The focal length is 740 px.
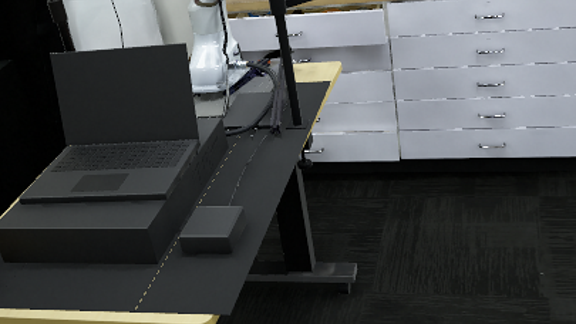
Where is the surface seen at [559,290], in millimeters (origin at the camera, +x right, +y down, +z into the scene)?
(935, 443, 2515)

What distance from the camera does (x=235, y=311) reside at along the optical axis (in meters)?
2.69

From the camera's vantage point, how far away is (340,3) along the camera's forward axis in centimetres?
287.5

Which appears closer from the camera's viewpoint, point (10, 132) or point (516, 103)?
point (516, 103)

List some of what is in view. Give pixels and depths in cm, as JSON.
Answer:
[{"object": "open laptop computer", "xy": [123, 91], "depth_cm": 172.2}, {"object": "small dark grey box", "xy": [208, 226], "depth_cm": 149.5}]

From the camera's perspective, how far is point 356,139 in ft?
10.37

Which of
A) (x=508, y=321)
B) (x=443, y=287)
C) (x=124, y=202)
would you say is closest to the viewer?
(x=124, y=202)

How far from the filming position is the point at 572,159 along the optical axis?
10.150ft

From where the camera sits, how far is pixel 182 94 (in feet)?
5.55

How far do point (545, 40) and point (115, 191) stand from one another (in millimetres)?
1873

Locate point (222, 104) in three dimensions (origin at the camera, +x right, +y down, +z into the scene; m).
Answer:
(-0.187, -0.165, 2.112)

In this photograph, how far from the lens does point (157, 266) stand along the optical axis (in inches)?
58.41

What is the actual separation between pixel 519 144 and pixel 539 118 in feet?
0.46

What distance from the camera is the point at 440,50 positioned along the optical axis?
287.9 cm

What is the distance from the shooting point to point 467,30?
2.81 metres

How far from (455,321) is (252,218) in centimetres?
117.0

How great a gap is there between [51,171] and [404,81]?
168.1 centimetres

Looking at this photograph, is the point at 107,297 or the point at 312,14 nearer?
the point at 107,297
